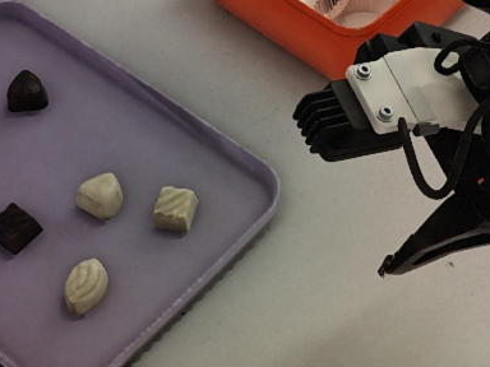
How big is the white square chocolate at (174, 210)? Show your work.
Physical size ≈ 2.8 cm
Edges: (172, 229), (178, 188)
Size in pixels = √((178 − 172)² + (229 − 188)²) = 41 px
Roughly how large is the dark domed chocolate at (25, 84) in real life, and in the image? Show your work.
Physical size ≈ 3.0 cm
Edges: (24, 70), (28, 110)
Size in pixels = √((28 − 24)² + (110 − 70)²) = 40 px
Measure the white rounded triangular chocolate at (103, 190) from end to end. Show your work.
Physical size ≈ 3.1 cm
Edges: (90, 213), (113, 173)
Size in pixels = √((113 − 90)² + (213 − 173)²) = 46 px
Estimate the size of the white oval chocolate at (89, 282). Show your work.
Physical size ≈ 3.4 cm
Edges: (66, 305), (103, 269)
Size in pixels = √((103 − 66)² + (305 − 269)²) = 52 px
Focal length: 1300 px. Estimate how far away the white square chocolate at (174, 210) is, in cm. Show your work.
Distance from the camera = focal length × physical size ÷ size in pixels = 1300 × 2.8 ÷ 41 = 88.8 cm
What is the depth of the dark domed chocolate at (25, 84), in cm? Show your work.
Distance from the camera = focal length × physical size ÷ size in pixels = 1300 × 3.0 ÷ 40 = 97.5 cm
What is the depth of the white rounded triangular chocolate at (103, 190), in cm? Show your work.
Distance from the camera = focal length × physical size ÷ size in pixels = 1300 × 3.1 ÷ 46 = 87.6 cm
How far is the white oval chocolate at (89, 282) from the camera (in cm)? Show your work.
Distance from the camera = focal length × physical size ÷ size in pixels = 1300 × 3.4 ÷ 52 = 85.0 cm
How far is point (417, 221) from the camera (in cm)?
86.6
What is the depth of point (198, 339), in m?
0.828
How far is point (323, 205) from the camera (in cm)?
88.0
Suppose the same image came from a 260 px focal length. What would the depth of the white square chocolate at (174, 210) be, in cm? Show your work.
Distance from the camera = focal length × physical size ÷ size in pixels = 260 × 2.8 ÷ 41 = 17.8 cm
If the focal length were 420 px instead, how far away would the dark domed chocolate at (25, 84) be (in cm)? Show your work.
Distance from the camera = focal length × physical size ÷ size in pixels = 420 × 3.0 ÷ 40 = 31.5 cm
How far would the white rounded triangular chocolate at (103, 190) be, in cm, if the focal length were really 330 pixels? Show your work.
Distance from the camera = focal length × physical size ÷ size in pixels = 330 × 3.1 ÷ 46 = 22.2 cm
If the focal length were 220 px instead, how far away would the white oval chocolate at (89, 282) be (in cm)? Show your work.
Distance from the camera = focal length × physical size ÷ size in pixels = 220 × 3.4 ÷ 52 = 14.4 cm
